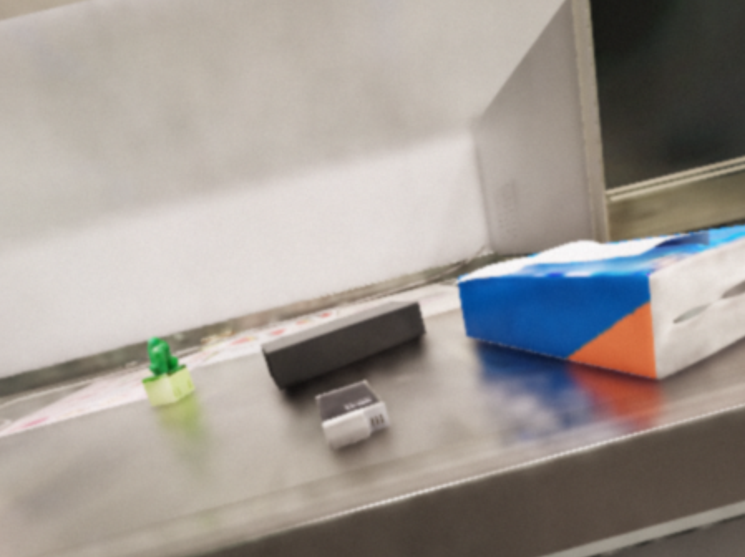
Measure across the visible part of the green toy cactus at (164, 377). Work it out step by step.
Real size ≈ 6.5 cm
Endpoints: (149, 340), (175, 401)
Apparent size = √((175 - 149)² + (401 - 340)²) = 66 px
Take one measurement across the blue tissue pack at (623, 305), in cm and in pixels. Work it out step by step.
Real size ≈ 6.5 cm
Endpoints: (616, 242), (631, 374)
Apparent size = √((631 - 616)² + (374 - 242)²) = 133 px
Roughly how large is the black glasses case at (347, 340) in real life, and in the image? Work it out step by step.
Real size ≈ 15.4 cm
Endpoints: (269, 367), (422, 316)
Apparent size = √((422 - 269)² + (367 - 316)²) = 161 px
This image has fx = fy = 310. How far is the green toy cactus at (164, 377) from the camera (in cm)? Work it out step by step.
Depth = focal length × real size / apparent size = 310 × 6.5 / 66 = 30.5 cm
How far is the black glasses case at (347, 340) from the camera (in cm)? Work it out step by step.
Depth = focal length × real size / apparent size = 310 × 15.4 / 161 = 29.7 cm
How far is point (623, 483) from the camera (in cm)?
11.6
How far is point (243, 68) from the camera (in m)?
0.605
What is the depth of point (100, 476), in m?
0.190
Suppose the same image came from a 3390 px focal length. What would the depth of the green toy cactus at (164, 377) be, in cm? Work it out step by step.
Depth = focal length × real size / apparent size = 3390 × 6.5 / 66 = 333.9 cm
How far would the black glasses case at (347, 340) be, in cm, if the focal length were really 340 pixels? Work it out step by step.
Depth = focal length × real size / apparent size = 340 × 15.4 / 161 = 32.5 cm
